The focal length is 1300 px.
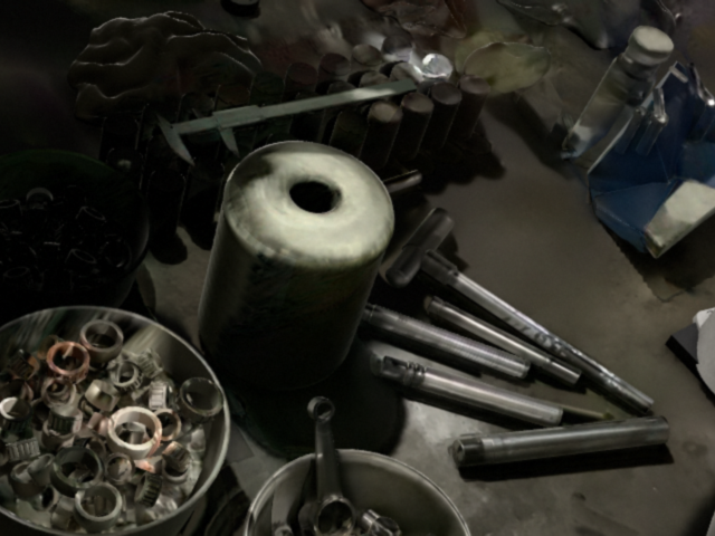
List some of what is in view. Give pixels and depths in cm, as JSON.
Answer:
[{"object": "thin metal rod", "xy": [569, 373], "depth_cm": 149.5}, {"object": "large cylinder roll", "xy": [279, 276], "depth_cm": 125.9}, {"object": "blue angular fixture", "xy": [635, 190], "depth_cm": 167.3}, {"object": "metal shaft", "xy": [431, 380], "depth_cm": 142.7}]

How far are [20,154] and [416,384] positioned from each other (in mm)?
503

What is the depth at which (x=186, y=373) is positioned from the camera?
1.301 metres

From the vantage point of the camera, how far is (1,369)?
50.14 inches

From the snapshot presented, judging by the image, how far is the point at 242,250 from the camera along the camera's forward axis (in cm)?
126.4

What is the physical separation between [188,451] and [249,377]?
7.45 inches

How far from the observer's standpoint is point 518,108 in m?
1.818

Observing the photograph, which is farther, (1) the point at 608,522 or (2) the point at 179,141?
(2) the point at 179,141

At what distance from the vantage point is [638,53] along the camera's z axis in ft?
5.379

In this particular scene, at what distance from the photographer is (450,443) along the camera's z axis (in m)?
1.408

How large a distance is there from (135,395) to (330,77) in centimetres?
55.7

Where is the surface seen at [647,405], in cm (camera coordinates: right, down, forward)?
(33.1, 15.8, 148.7)

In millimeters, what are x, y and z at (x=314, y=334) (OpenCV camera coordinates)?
(-44, 68, 1327)

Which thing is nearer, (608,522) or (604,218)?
(608,522)

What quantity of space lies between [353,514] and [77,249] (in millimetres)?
412

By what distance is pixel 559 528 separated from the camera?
1.368m

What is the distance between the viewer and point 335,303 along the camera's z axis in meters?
1.298

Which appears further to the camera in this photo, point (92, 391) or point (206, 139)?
point (206, 139)
